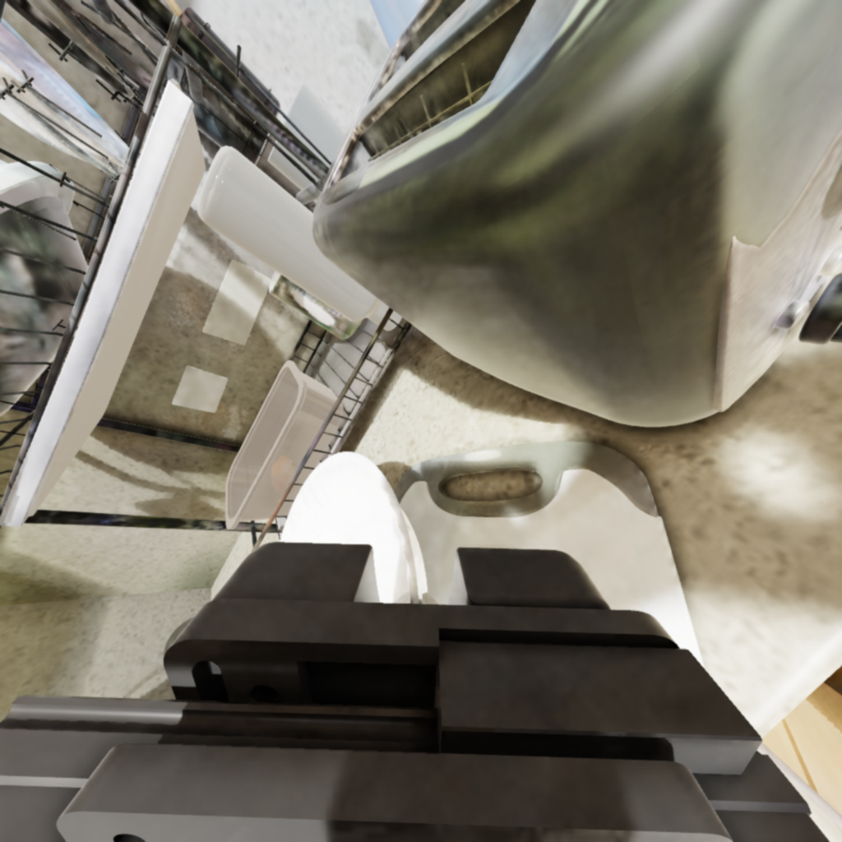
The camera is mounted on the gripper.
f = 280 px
The off-center distance of the dish rack located at 128,279 from the gripper centerline is 233 millimetres to the left.
The up/down move of the end effector in its own frame that lines it up with the dish rack located at 128,279 is 167 millimetres up.
To be level with the dish rack located at 128,279, the gripper must still advance 138 millimetres.
